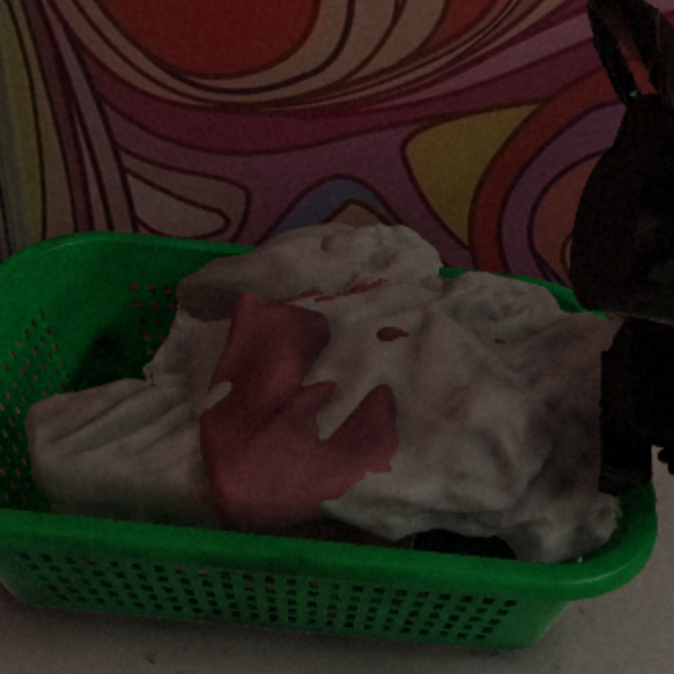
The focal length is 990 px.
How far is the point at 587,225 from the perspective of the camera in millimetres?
355

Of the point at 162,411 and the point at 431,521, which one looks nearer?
the point at 431,521

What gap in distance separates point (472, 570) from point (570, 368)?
13.6 centimetres

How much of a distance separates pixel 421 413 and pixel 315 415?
5.1cm

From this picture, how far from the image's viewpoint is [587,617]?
0.531 m

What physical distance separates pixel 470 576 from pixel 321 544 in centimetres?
6.7

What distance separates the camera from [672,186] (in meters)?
0.314

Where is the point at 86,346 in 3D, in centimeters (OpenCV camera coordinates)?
(-16.0, 0.7, 65.0)

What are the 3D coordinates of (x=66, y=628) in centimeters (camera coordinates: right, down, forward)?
(-13.9, 15.1, 50.8)

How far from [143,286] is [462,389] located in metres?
0.264

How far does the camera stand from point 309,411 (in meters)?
0.470

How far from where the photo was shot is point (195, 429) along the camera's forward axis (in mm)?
489

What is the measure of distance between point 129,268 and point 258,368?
181mm

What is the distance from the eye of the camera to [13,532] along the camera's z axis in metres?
0.425

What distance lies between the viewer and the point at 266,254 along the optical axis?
2.021 feet

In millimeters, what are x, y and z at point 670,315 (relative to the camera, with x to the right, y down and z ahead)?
(115, -7, 335)

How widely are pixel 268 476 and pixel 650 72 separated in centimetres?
23.4

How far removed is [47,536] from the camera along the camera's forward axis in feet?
1.394

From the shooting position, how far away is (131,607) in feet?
1.644

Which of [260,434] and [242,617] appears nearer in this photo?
[260,434]
